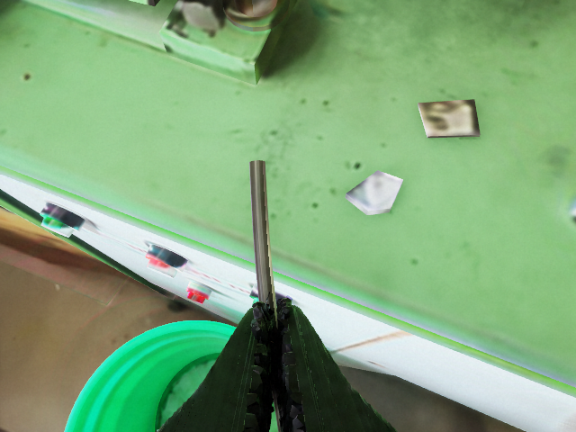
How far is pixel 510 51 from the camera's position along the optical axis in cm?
19.5

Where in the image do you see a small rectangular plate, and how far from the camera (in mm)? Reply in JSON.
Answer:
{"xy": [455, 125], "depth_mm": 182}

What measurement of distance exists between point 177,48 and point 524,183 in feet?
0.503

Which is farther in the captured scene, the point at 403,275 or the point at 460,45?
the point at 460,45

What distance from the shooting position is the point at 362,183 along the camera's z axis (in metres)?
0.175

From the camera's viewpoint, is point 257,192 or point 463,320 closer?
point 257,192

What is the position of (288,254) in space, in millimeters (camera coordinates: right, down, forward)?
(0, 15, 170)

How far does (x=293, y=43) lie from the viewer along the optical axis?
0.648ft

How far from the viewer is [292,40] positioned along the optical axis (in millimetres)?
198

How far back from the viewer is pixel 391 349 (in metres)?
0.336

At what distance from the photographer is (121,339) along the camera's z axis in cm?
89.1

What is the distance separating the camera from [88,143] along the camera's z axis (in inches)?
7.26

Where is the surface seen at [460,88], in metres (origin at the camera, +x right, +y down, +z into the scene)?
(0.074, -0.055, 0.190)

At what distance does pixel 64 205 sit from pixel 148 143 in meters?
0.146

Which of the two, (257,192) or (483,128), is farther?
(483,128)

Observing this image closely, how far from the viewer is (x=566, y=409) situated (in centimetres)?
27.5

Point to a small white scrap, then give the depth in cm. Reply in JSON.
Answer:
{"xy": [385, 190], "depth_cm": 17.4}

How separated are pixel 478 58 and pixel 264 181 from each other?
140mm

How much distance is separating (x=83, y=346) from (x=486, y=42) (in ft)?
3.012
